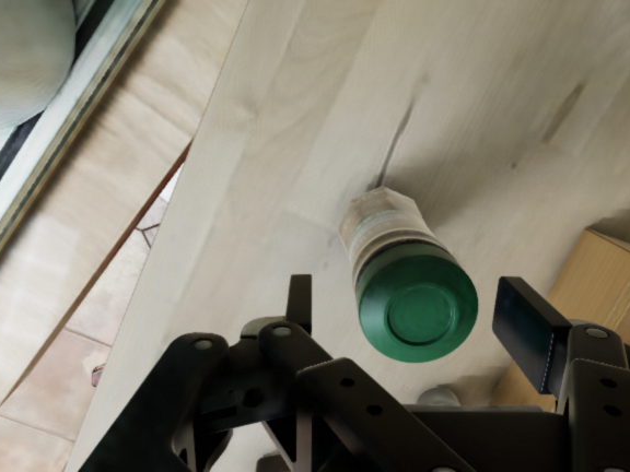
How far away from the viewer does the spice jar at (364, 242) sit? Tell me briefly.
The distance between the lens and the spice jar at (364, 242) is 19.1 centimetres.

So how far away from us is the surface at (454, 465) in this picture? Tell me briefly.
From the lens, the surface at (454, 465) is about 7.1 centimetres away.

Find the real distance, not the image one, between the surface at (375, 180) and the surface at (571, 207). Tell me briefly.
The distance separating the surface at (375, 180) and the surface at (571, 207) is roughly 11.3 centimetres.

